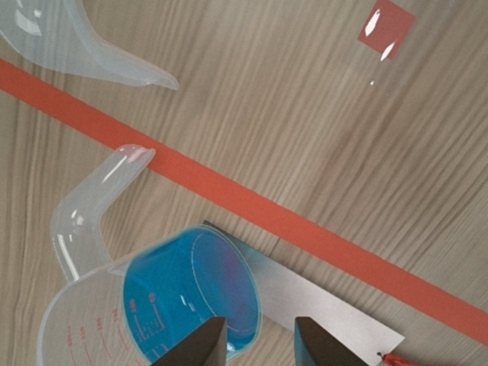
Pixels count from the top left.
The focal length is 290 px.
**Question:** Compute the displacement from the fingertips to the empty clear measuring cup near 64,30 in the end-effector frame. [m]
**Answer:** left by 0.069 m, up by 0.092 m, forward by 0.036 m

